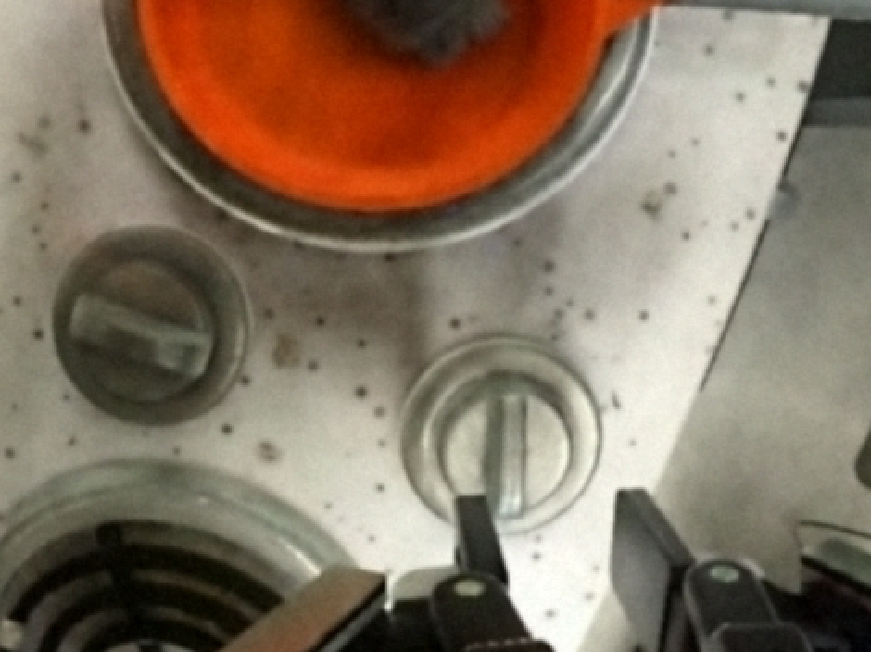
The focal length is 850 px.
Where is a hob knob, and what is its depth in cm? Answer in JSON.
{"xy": [499, 426], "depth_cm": 19.8}
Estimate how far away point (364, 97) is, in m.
0.174
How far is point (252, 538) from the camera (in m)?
0.218
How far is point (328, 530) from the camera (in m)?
0.230
